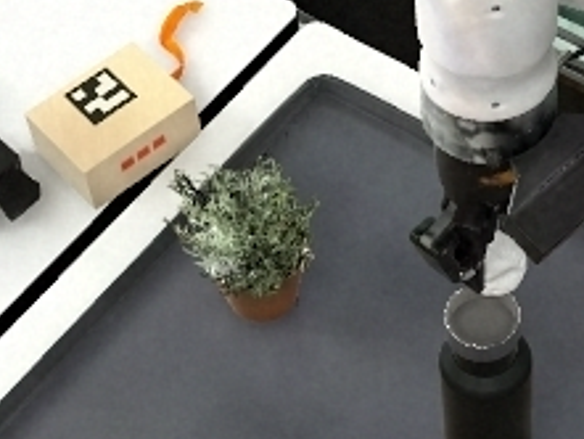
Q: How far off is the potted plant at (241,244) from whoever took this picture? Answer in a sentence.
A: From the lens, the potted plant at (241,244) is about 1.72 m away.
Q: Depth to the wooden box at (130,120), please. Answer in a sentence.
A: The camera depth at the wooden box at (130,120) is 1.92 m.
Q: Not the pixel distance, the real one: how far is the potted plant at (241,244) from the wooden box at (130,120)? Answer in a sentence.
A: A straight line from the potted plant at (241,244) to the wooden box at (130,120) would be 0.25 m long.
